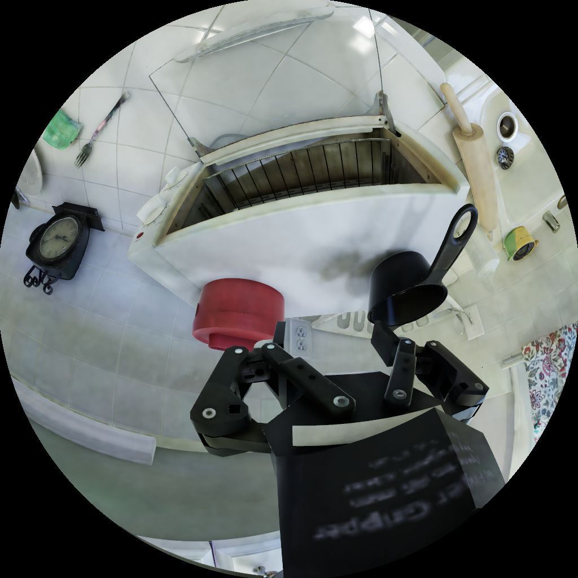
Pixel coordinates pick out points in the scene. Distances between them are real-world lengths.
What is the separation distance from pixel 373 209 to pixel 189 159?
312 mm

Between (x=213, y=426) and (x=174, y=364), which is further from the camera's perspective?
(x=174, y=364)

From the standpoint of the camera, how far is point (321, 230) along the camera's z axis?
0.515 ft

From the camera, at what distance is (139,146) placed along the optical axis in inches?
8.56

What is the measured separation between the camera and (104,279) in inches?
13.04

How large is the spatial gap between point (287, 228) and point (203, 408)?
0.448ft

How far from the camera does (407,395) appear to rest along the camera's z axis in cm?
6.3

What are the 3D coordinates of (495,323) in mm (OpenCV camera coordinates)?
(671, 111, 397)

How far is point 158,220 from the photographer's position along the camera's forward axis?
0.615 feet

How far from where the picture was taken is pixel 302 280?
0.227 metres

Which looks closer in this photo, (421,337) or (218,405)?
(218,405)

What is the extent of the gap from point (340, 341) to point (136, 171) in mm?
717

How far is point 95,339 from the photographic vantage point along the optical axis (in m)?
0.275

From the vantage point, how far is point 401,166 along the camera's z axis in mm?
184

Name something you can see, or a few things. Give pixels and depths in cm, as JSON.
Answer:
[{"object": "white dish rack", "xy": [441, 311], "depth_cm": 58.0}, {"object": "oven rack", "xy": [287, 152], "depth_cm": 20.8}, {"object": "black measuring cup", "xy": [411, 269], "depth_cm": 15.4}, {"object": "black clock", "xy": [62, 260], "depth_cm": 23.4}, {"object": "wooden rolling pin", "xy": [486, 208], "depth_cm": 24.4}]

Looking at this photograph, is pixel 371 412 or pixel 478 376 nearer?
pixel 371 412

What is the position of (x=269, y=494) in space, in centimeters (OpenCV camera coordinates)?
(-2.6, 27.6, 16.8)

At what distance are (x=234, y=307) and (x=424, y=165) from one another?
9.35 inches
